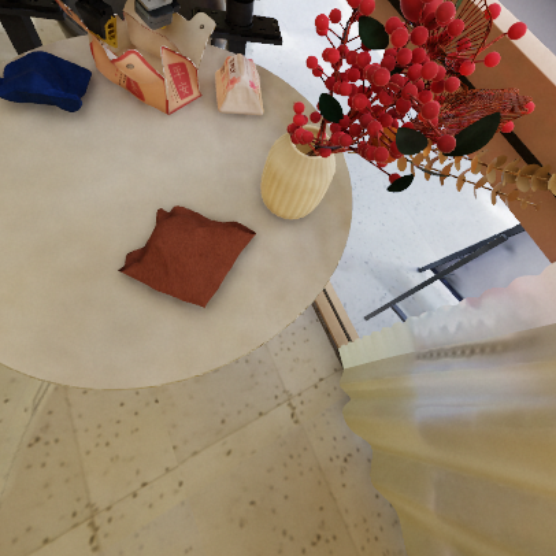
Operator: Give the depth of the blue cloth @ column 47, row 88 relative to the camera.
Robot: I'd say 49.6 cm.
Operator: What's the distance to the brown cloth @ column 178, row 270 from the camera position?
Robot: It's roughly 46.7 cm from the lens.
Operator: How far back from the lens is the spot at column 36, row 238?
Robot: Roughly 47.7 cm.
Operator: Has the spot at column 103, row 177 got more than 30 cm of space between it and the camera?
Robot: Yes.
Operator: Which of these is closer to the viewer: the spot at column 282, row 221 or the spot at column 178, row 362?
Robot: The spot at column 178, row 362 is nearer the lens.
